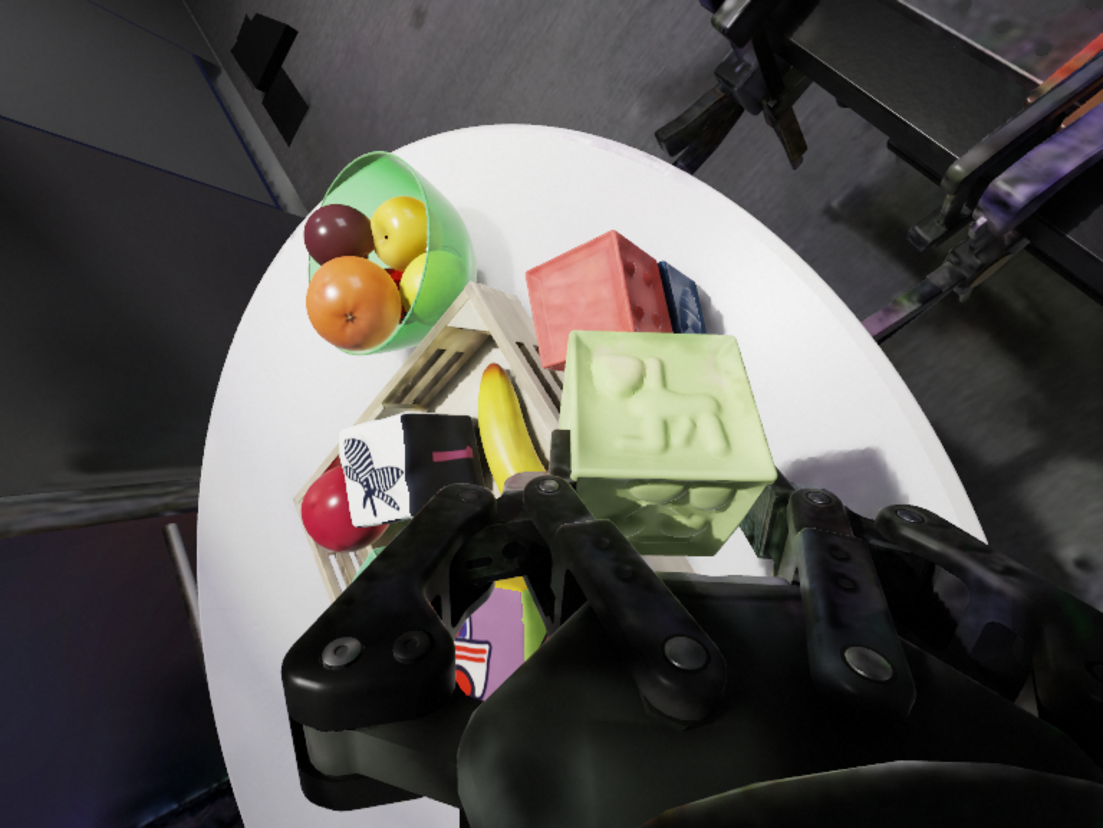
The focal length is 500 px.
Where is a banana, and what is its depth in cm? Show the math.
Pixel: (499, 423)
Opposite edges: (480, 434), (522, 417)
Apparent size = sqrt((522 - 480)^2 + (434 - 417)^2) = 45 px
Real size: about 3.4 cm
Depth = focal length * real size / apparent size = 500 * 3.4 / 45 = 37.8 cm
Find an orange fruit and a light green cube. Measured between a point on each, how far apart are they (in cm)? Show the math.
Orange fruit: at (339, 298), depth: about 35.8 cm
Light green cube: at (684, 411), depth: about 14.2 cm
Offset in the image plane: about 20.6 cm
Depth offset = 35.8 - 14.2 = 21.6 cm
Total distance = sqrt(offset in the image plane^2 + depth offset^2) = sqrt(20.6^2 + 21.6^2) = 29.8 cm
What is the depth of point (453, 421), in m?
0.40
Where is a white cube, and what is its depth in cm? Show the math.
Pixel: (397, 467)
Opposite edges: (344, 478), (477, 451)
Apparent size = sqrt((477 - 344)^2 + (478 - 451)^2) = 136 px
Real size: about 10.4 cm
Depth = focal length * real size / apparent size = 500 * 10.4 / 136 = 38.2 cm
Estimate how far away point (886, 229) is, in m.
1.15
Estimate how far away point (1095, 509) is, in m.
0.96
